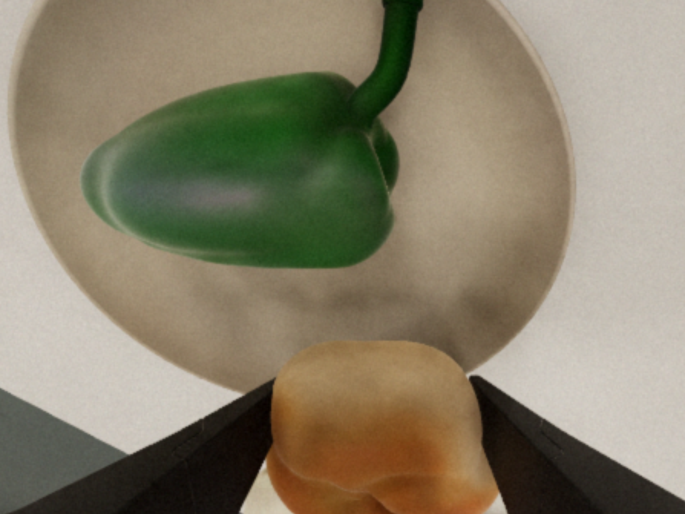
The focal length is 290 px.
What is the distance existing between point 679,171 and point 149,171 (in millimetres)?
208

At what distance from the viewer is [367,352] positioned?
10.9 cm

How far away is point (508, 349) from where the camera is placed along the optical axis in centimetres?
18.8

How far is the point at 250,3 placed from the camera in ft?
0.34

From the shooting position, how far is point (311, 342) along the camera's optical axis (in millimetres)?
202

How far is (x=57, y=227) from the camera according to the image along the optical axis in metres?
0.15

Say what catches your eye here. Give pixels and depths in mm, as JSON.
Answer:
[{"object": "orange brown bread roll", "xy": [348, 416], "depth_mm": 96}]

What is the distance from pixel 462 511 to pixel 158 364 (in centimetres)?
22.0

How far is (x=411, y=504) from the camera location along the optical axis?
0.10 meters

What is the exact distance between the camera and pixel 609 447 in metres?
0.23

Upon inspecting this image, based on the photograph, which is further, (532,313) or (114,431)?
(114,431)

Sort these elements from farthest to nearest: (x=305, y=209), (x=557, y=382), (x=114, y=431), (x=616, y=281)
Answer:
(x=114, y=431) → (x=557, y=382) → (x=616, y=281) → (x=305, y=209)

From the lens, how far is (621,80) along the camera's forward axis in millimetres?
95

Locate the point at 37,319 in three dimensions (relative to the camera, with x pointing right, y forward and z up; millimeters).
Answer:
(-188, 236, -37)

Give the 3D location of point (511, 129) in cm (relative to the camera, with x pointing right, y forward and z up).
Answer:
(7.0, 10.3, 5.2)

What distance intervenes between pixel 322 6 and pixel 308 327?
16.4cm

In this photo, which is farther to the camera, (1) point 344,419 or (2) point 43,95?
(2) point 43,95

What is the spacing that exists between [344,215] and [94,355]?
254 millimetres
